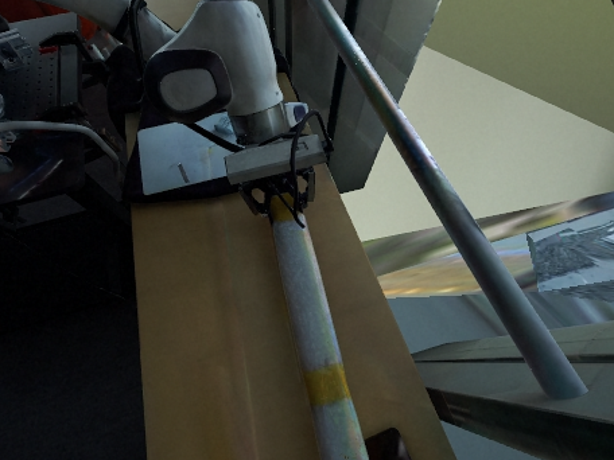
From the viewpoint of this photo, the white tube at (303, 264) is 49.3 centimetres away.
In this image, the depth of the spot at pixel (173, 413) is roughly 44.1 centimetres.
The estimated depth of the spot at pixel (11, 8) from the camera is 117.8 centimetres.
